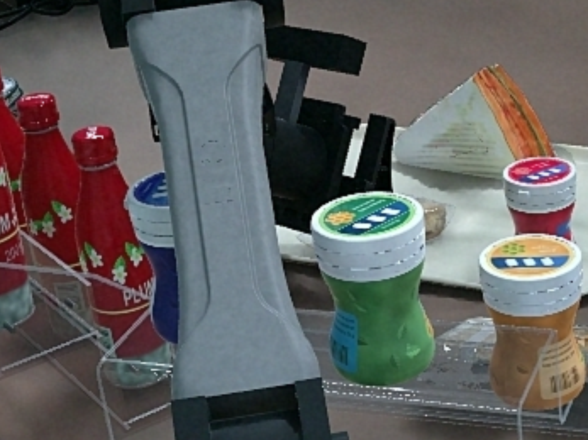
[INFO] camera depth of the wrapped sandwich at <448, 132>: 51 in
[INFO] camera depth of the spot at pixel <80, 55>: 70 in
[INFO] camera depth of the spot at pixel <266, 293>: 26 in
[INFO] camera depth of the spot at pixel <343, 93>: 61 in
